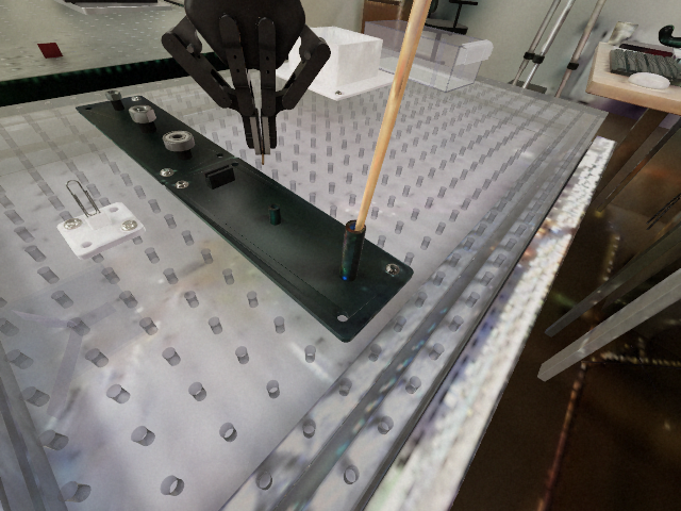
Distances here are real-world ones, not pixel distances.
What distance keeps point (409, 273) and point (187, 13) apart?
0.773ft

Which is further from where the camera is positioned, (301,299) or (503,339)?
(503,339)

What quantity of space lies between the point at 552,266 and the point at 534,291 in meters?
0.041

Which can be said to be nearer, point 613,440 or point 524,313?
point 524,313

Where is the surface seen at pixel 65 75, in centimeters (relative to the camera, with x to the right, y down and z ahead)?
(-33.4, -21.9, 35.0)

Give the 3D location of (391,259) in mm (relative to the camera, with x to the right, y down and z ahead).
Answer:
(34, 3, 196)

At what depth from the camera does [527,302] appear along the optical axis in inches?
8.70

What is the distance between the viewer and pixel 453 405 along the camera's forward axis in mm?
165

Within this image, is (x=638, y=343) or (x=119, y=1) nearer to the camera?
(x=119, y=1)

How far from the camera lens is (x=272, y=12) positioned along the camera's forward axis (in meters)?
0.207

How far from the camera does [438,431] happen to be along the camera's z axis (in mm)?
155

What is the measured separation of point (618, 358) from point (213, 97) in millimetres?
1443

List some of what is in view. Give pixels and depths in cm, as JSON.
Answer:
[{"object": "black plate", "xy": [313, 259], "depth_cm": 19.0}, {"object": "medium metal ring", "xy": [135, 112], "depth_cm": 27.3}, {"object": "wooden stick", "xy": [403, 66], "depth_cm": 10.0}, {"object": "large metal ring", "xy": [175, 142], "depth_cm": 24.5}, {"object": "small white block", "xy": [96, 229], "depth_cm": 19.0}]

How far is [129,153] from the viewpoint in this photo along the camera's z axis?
26.2cm

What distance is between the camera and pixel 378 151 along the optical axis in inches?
4.81

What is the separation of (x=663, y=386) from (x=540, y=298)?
1.259m

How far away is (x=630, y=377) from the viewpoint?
98.2 cm

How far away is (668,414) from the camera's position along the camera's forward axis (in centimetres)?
90.6
